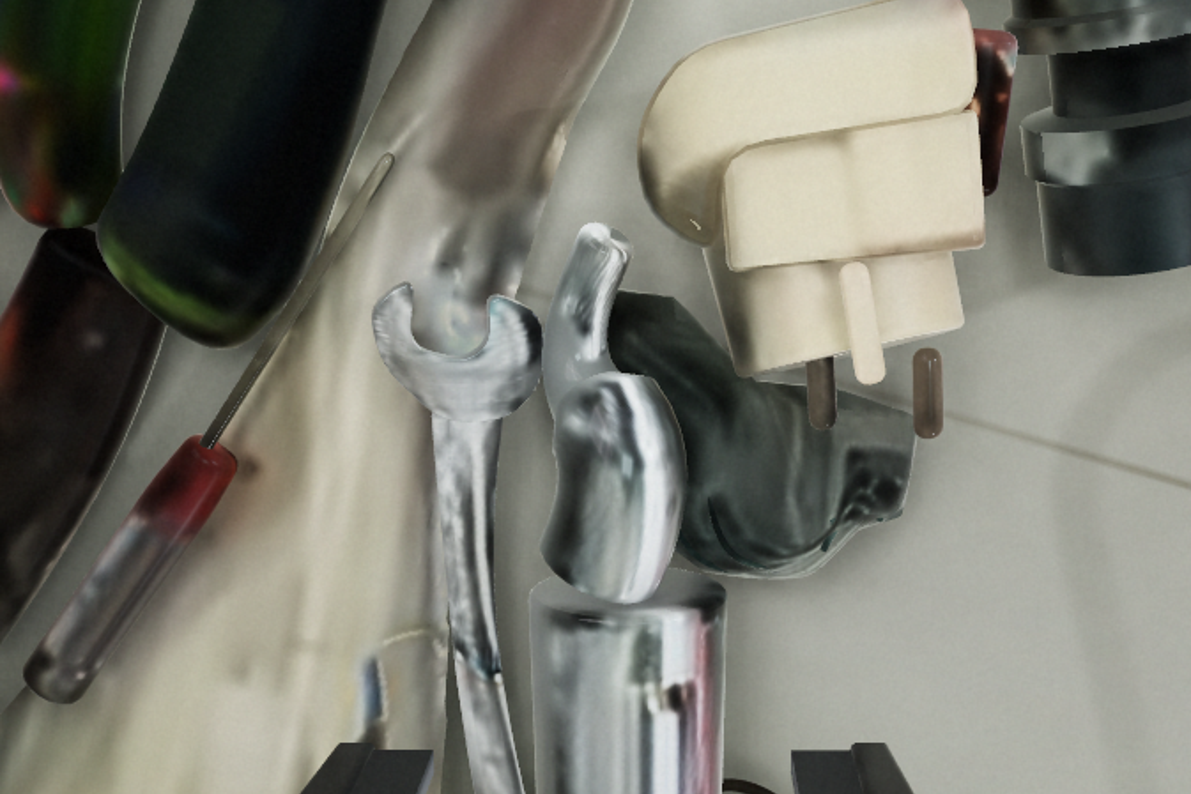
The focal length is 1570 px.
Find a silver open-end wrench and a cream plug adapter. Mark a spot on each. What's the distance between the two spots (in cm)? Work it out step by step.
Silver open-end wrench: pixel (473, 442), depth ≈ 25.6 cm
Cream plug adapter: pixel (882, 108), depth ≈ 21.6 cm
Offset in the image plane ≈ 7.6 cm
Depth offset = 25.6 - 21.6 = 4.0 cm
Distance = sqrt(offset in the image plane^2 + depth offset^2) = sqrt(7.6^2 + 4.0^2) = 8.6 cm
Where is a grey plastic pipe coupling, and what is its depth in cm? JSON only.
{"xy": [1137, 45], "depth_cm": 22.4}
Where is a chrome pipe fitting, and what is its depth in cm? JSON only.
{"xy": [659, 702], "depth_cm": 24.5}
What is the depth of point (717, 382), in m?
0.25
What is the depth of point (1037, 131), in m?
0.23
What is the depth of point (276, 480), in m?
0.26
